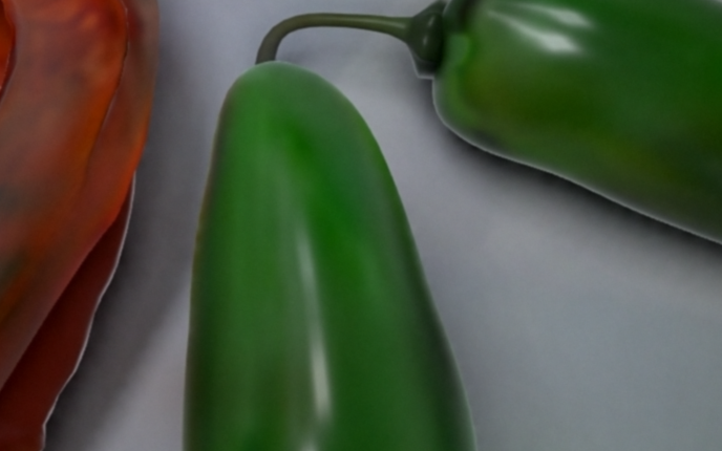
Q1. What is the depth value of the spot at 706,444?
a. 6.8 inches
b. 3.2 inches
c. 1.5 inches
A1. a

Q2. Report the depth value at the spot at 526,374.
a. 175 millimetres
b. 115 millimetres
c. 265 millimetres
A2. a

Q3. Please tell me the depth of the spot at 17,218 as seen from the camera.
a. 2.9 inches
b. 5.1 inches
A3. b

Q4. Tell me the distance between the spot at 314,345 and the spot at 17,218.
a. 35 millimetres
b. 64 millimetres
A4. b

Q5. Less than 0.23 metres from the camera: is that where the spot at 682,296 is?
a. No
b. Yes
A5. b

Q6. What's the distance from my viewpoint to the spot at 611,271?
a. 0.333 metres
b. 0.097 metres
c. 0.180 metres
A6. c

